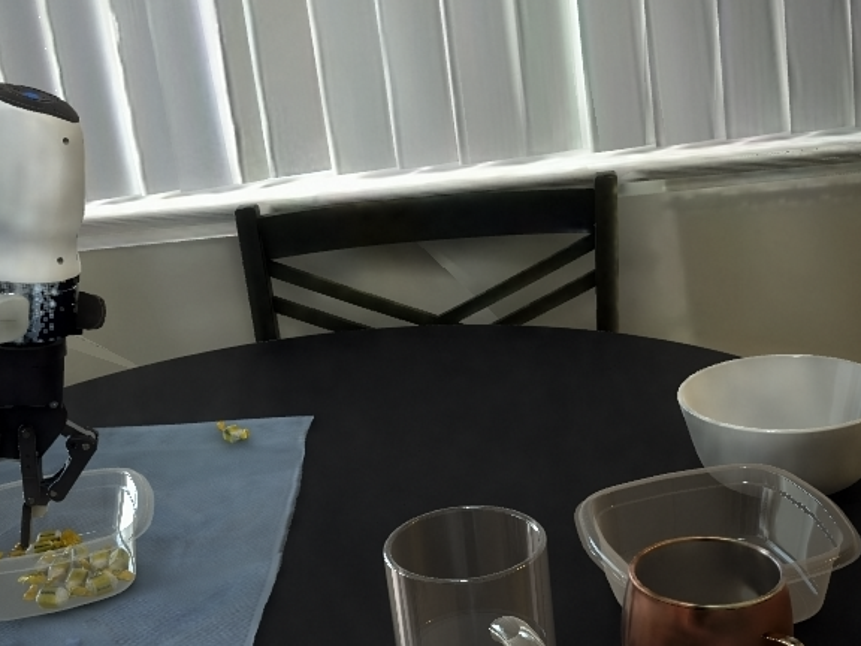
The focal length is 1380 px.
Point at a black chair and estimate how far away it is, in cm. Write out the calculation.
Position in the image: (414, 216)
Endpoints: (242, 261), (618, 251)
Apparent size = sqrt((618 - 242)**2 + (261 - 251)**2) = 376 px
Physical size ~ 44.3 cm
Distance from the camera = focal length * physical size / apparent size = 1380 * 44.3 / 376 = 162.6 cm
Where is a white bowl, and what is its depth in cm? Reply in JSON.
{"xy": [787, 413], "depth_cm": 115.0}
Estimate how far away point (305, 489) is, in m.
1.200
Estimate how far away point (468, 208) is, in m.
1.651
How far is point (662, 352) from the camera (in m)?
1.408
